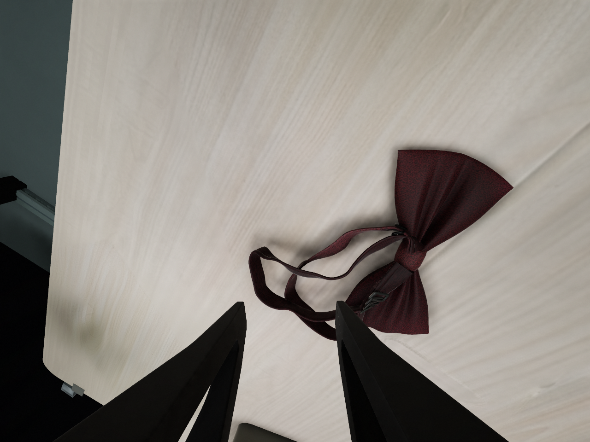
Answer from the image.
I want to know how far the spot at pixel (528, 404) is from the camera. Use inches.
7.4

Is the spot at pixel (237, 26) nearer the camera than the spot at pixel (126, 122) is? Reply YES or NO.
YES

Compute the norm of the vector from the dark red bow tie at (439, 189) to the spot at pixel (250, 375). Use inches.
9.8

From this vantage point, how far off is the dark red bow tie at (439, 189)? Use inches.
5.1

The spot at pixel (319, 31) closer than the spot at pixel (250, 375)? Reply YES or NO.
YES

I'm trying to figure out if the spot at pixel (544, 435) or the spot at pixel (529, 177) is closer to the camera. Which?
spot at pixel (529, 177)

